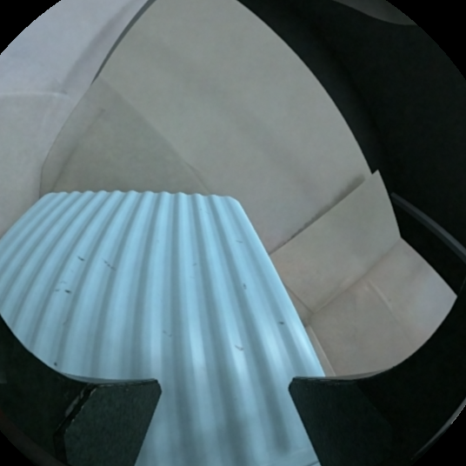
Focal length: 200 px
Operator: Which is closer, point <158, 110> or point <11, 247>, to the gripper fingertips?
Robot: Pretty sure it's point <11, 247>.
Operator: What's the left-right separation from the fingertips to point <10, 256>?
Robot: Looks like 25.0 centimeters to the left.
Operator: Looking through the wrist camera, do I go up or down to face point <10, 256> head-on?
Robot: Go up.
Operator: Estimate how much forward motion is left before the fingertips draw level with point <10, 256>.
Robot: 5.8 centimeters or so.
